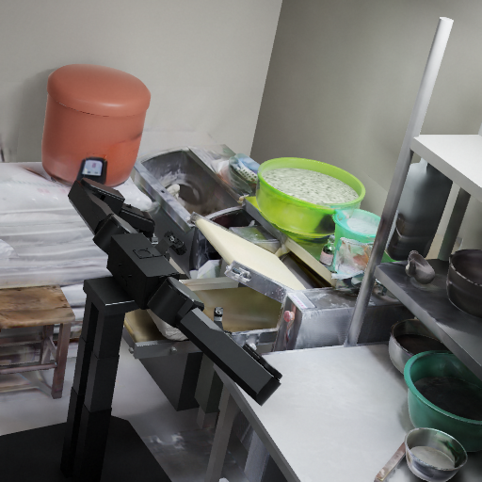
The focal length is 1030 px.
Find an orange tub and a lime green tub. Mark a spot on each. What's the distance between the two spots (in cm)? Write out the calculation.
Orange tub: at (84, 144), depth ≈ 408.6 cm
Lime green tub: at (293, 207), depth ≈ 378.3 cm
Gap in the image plane ≈ 85.3 cm
Depth gap = 408.6 - 378.3 = 30.3 cm
Straight-line distance = √(gap in the image plane² + depth gap²) = √(85.3² + 30.3²) = 90.5 cm
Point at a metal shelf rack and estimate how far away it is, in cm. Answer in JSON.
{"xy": [464, 152], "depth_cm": 314.3}
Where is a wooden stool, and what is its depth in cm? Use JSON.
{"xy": [36, 310], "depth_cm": 408.3}
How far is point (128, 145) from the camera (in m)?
4.178
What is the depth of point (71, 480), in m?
3.500
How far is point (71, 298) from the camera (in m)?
4.335
